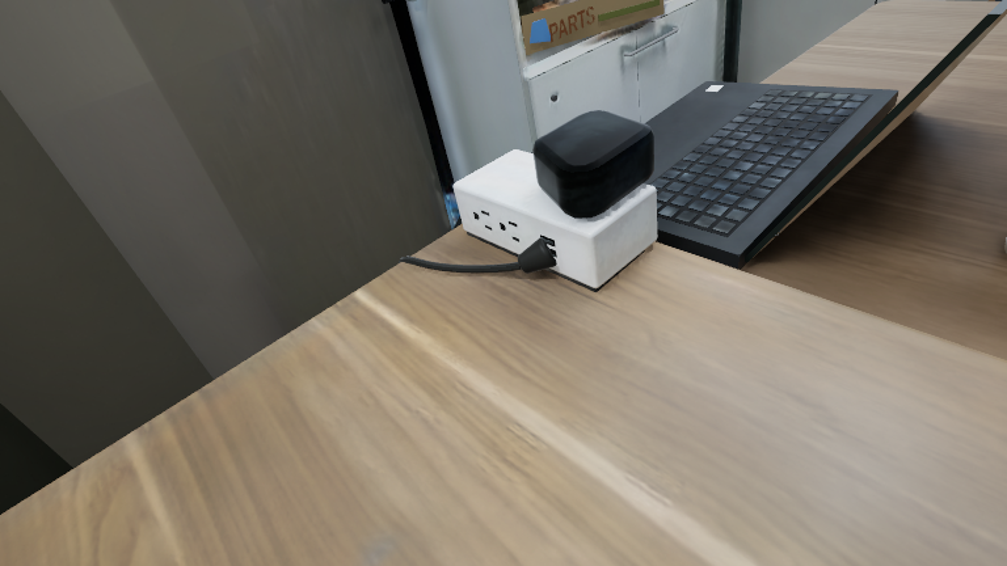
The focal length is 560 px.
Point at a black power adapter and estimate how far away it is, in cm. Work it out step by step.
Position in the image: (565, 156)
Edge pixels: (543, 191), (651, 129)
Apparent span = √((651 - 543)² + (191 - 129)²) = 125 px
True span ≈ 8.0 cm
Depth = focal length · true span / apparent span = 560 · 8.0 / 125 = 35.8 cm
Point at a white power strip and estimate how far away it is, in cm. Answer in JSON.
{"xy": [620, 236], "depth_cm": 36.4}
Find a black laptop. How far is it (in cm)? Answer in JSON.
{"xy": [727, 191], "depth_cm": 47.8}
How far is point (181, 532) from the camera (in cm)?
28.4
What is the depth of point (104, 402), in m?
1.360
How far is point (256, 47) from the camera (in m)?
1.330
